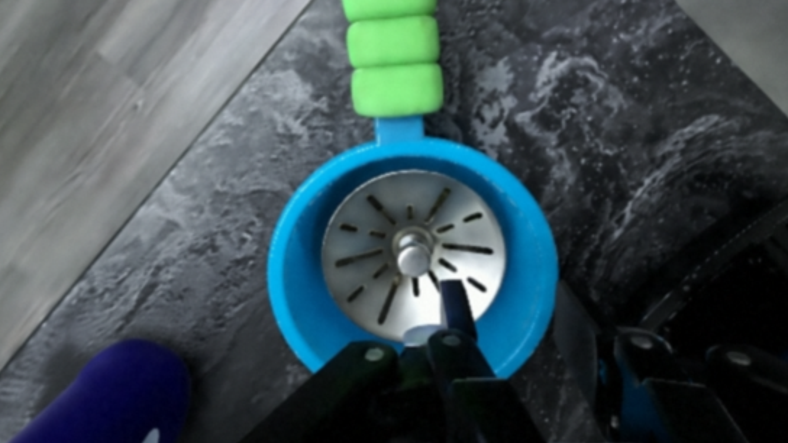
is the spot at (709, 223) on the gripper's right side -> yes
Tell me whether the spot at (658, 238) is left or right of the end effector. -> right
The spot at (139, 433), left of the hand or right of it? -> left
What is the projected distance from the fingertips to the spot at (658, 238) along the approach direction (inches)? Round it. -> 3 inches
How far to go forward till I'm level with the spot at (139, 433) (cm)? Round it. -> 3 centimeters
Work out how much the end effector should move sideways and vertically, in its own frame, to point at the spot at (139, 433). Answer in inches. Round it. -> left: 6 inches, then down: 3 inches
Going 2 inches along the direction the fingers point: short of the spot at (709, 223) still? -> yes
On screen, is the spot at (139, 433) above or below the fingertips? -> below
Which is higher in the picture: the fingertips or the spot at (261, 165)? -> the spot at (261, 165)
